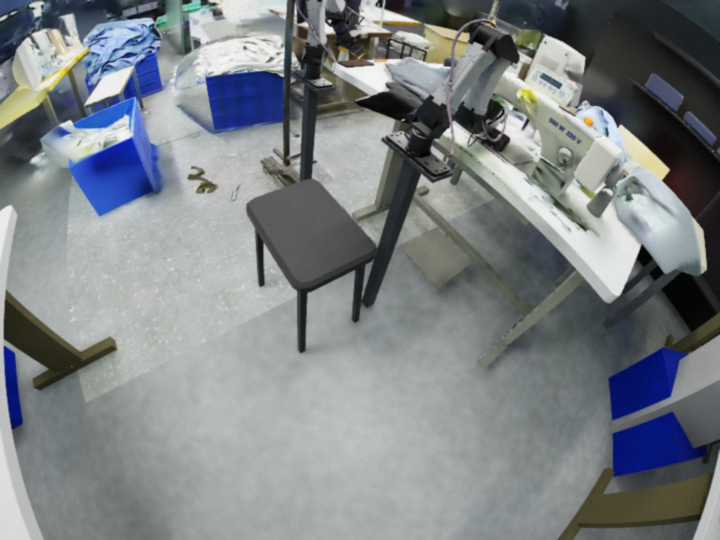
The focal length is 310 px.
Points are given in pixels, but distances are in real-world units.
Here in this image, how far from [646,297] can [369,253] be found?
165.4cm

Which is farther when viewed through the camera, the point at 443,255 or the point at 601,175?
the point at 443,255

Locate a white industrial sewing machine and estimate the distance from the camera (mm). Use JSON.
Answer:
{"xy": [597, 156], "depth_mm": 643}

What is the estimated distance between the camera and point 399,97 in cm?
98.2

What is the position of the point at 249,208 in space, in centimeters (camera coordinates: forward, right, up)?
(100.2, -37.1, 20.7)

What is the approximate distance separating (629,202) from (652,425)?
1096mm

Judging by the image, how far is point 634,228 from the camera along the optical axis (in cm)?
80.6

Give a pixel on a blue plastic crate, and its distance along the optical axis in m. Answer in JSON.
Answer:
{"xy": [240, 98], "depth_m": 1.967}

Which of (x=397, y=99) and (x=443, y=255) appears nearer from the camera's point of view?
(x=397, y=99)

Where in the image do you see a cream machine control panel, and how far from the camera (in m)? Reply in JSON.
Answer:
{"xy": [563, 95], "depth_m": 0.705}

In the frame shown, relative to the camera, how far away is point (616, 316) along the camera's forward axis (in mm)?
1482

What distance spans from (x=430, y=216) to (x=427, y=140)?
1.042 m

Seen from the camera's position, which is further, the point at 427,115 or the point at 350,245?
the point at 350,245

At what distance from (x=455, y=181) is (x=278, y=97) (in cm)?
147.7

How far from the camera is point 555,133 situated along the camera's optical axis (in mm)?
728

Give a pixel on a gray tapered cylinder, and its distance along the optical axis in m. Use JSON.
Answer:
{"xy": [598, 201], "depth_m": 0.791}

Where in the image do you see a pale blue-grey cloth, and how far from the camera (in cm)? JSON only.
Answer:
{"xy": [666, 211], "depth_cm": 77.9}

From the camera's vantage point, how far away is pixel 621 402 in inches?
46.96

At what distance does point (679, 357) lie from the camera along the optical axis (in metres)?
1.006

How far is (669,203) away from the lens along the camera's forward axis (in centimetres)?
78.7

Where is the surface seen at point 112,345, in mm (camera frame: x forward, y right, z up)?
(1048, -1085, -330)

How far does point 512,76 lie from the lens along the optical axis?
0.793 m
